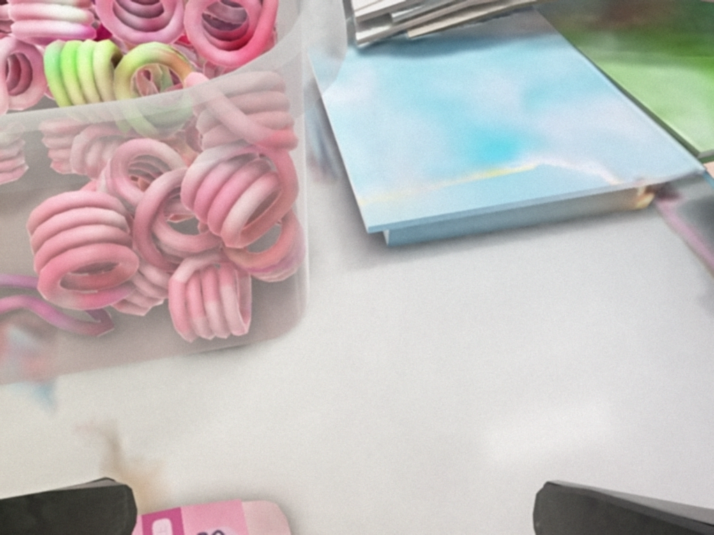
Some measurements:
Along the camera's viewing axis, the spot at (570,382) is 20.4cm out.
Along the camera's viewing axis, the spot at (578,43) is 30.8cm out.
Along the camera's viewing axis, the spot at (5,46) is 21.2cm out.
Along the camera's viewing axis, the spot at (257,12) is 20.0cm out.
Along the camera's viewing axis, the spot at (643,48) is 30.5cm out.
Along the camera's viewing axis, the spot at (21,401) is 20.3cm out.
